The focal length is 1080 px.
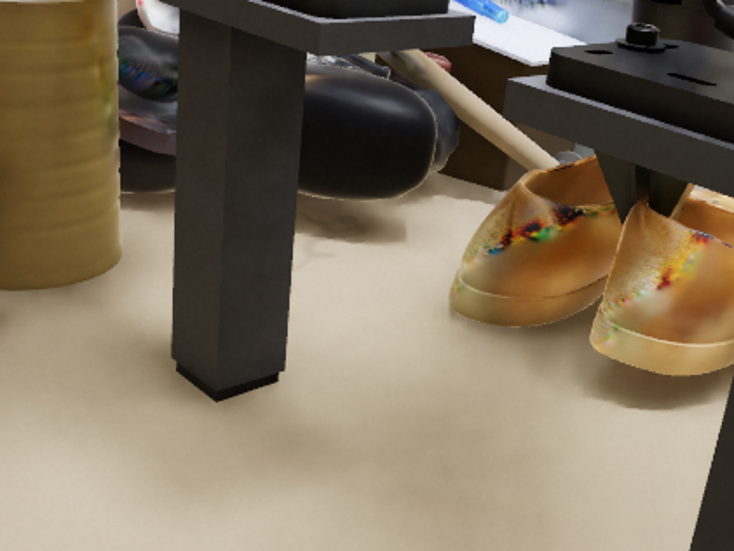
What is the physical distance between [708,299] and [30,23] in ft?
1.25

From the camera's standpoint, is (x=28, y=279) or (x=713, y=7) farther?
(x=28, y=279)

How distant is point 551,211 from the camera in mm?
628

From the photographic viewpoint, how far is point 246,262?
1.690 feet

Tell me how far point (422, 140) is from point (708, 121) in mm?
449

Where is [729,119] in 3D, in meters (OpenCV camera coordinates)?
(0.093, -0.040, 0.277)

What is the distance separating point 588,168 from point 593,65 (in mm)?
421

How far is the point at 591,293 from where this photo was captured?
658 mm

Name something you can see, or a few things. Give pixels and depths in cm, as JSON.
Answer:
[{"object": "wooden handle", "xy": [497, 133], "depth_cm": 82.8}]

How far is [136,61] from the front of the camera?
2.438 ft

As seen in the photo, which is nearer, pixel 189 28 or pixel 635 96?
pixel 635 96

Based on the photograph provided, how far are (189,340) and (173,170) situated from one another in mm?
268

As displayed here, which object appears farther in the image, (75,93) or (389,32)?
(75,93)

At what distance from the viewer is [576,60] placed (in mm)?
311

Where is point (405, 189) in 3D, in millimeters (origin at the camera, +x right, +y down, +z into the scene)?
(26, -59, 741)

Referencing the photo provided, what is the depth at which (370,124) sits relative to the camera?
71.5 centimetres

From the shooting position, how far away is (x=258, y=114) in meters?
0.49

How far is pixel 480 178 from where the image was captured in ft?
2.90
